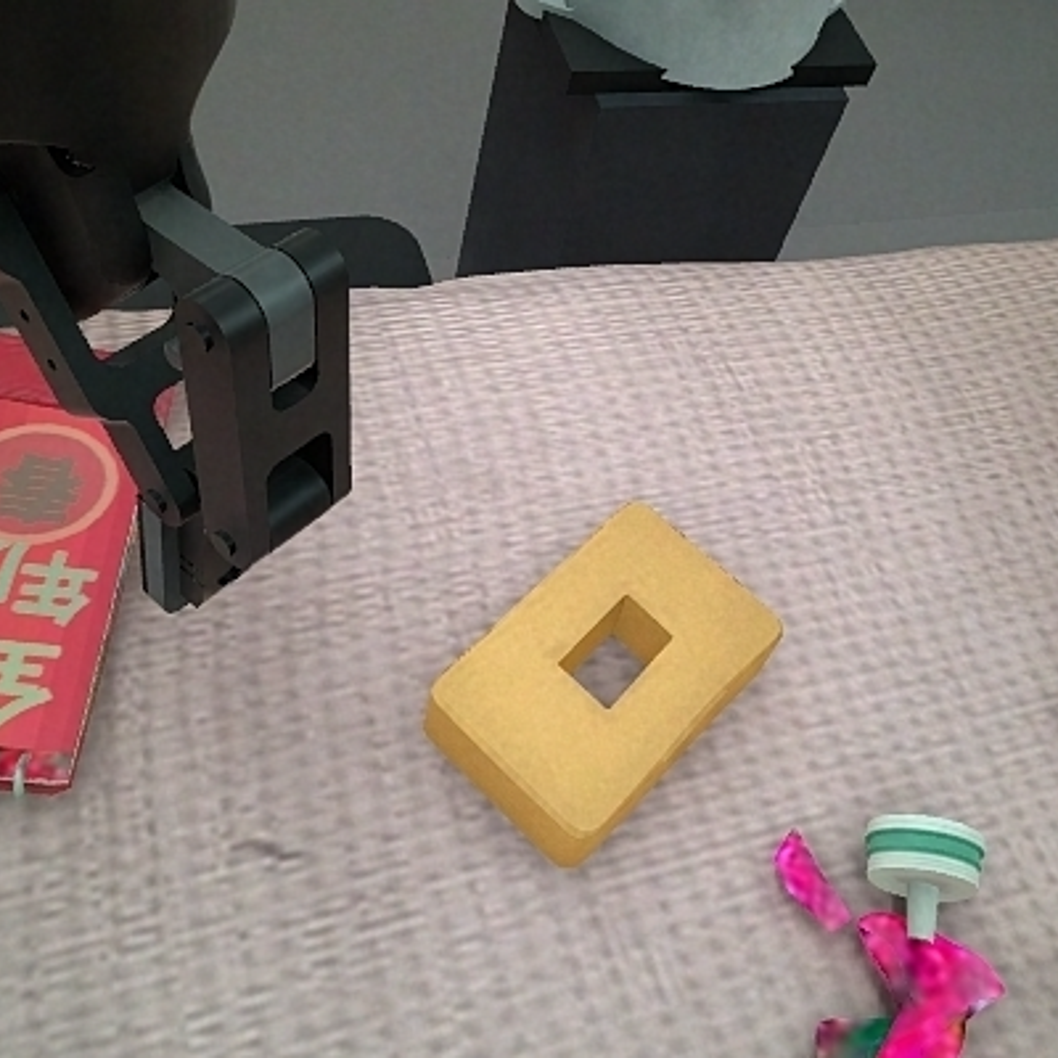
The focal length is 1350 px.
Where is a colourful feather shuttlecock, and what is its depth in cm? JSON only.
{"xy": [942, 1001], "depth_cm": 41.5}
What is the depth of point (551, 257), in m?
0.749
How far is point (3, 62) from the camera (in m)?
0.175
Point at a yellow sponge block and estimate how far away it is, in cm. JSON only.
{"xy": [694, 620], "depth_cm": 46.4}
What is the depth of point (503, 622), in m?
0.447
